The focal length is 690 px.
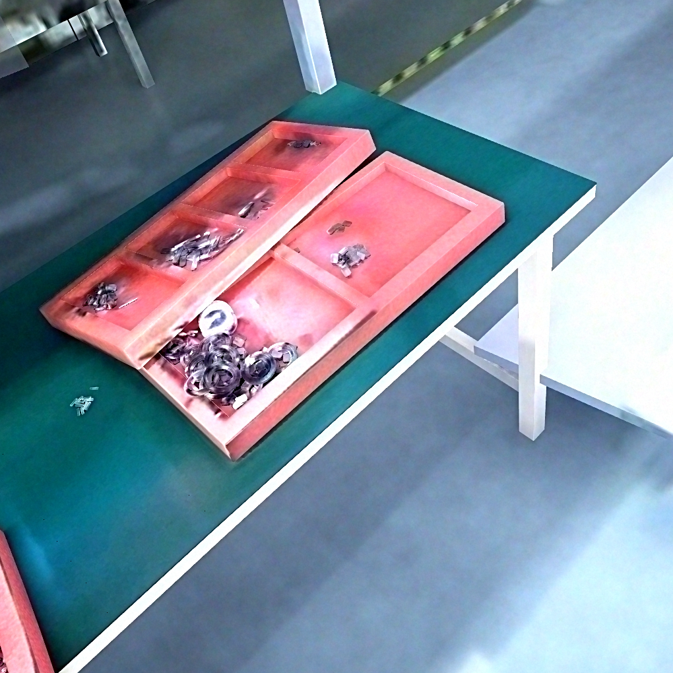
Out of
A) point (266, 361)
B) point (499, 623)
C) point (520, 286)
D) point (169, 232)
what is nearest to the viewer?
point (266, 361)

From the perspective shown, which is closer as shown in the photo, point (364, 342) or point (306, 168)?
point (364, 342)

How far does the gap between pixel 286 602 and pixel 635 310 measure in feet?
2.975

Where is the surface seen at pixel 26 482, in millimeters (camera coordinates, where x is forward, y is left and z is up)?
(803, 353, -165)

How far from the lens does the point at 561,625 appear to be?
4.067ft

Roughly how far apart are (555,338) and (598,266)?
8.82 inches

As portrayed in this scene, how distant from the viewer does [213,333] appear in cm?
85.5

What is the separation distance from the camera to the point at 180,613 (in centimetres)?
140.2

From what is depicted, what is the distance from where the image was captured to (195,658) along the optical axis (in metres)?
1.340

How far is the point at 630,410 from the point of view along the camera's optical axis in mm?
1226

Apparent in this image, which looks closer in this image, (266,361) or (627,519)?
(266,361)

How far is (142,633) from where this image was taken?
1392mm

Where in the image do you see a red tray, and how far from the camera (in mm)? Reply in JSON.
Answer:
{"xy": [148, 333], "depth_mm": 820}

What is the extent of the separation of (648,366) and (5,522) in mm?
1085

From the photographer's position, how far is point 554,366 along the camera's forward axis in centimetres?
131.9

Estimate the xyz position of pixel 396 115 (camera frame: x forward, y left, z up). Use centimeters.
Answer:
(114.0, -10.1, 37.3)

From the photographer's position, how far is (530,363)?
50.64 inches
